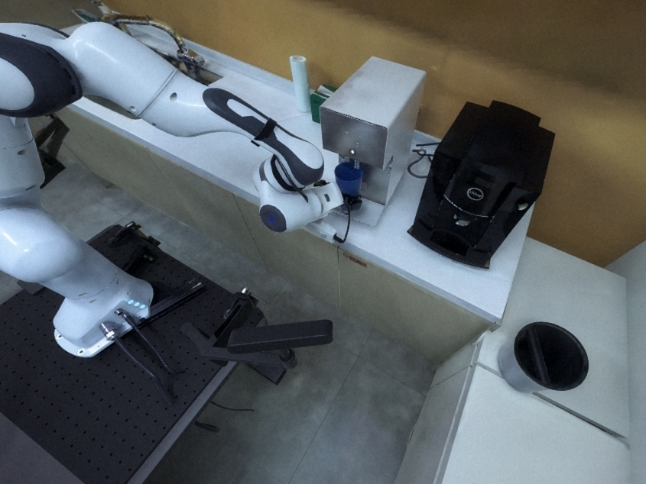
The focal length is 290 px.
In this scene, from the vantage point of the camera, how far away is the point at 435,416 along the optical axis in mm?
984

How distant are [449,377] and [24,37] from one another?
132.7cm

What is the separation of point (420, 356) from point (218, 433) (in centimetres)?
100.8

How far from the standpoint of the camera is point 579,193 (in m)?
0.897

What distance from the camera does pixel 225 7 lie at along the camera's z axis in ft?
4.421

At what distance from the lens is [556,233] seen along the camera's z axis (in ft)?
3.507

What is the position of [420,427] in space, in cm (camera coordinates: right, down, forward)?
(42.0, 77.1, 113.9)

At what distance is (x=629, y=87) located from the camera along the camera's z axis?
624 mm

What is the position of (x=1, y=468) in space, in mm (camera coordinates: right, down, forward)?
(-676, 497, 822)

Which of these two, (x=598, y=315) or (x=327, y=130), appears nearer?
(x=327, y=130)

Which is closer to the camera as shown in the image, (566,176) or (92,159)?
(566,176)

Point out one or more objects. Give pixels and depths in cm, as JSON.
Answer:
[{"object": "faucet", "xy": [190, 62], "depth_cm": 153.1}, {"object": "white paper towel roll", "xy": [299, 83], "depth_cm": 122.4}, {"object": "black coffee machine", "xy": [498, 165], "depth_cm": 60.3}, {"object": "dispenser", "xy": [386, 99], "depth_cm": 69.4}, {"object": "grey cylindrical container", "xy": [514, 374], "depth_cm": 69.9}]

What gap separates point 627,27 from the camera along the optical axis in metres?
0.560

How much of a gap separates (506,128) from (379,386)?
1309mm

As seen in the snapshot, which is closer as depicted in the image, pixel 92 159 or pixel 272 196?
pixel 272 196

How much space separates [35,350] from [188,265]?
101.2cm

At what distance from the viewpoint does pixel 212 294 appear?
3.262 feet

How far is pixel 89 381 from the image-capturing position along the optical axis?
0.892 metres
